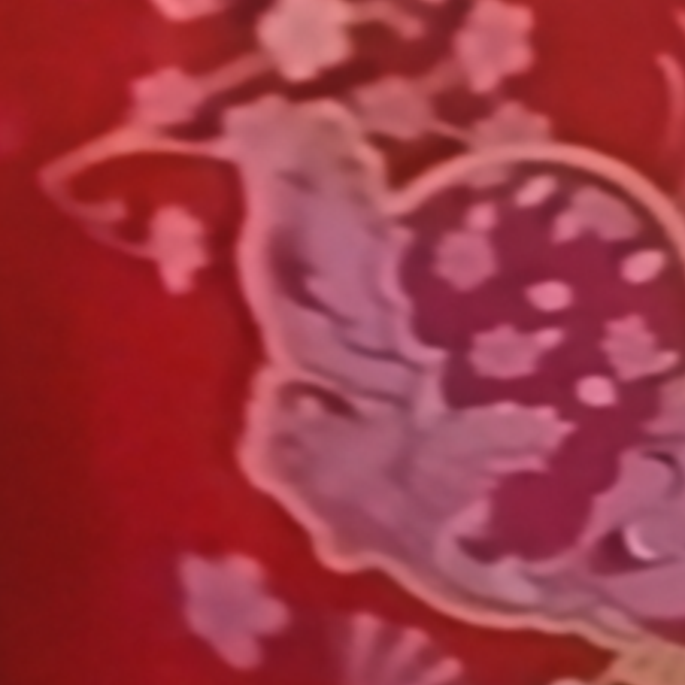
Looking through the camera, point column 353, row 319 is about 0.19 m away.
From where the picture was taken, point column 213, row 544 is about 0.20 m away.
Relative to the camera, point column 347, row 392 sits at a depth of 0.20 m.
